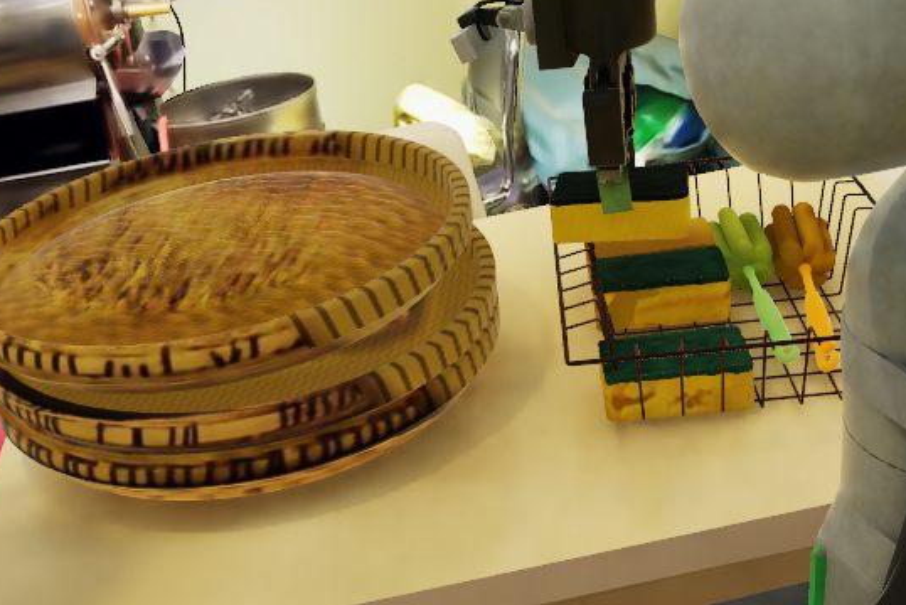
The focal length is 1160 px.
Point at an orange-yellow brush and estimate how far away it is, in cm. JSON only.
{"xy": [795, 238], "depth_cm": 97.6}
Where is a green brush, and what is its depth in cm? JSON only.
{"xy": [745, 250], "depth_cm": 97.5}
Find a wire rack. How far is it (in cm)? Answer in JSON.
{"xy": [723, 348], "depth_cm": 76.1}
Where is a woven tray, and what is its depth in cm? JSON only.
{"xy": [440, 391], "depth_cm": 84.7}
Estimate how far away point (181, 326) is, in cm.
82.6
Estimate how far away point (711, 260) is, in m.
0.97
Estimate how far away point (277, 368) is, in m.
0.79
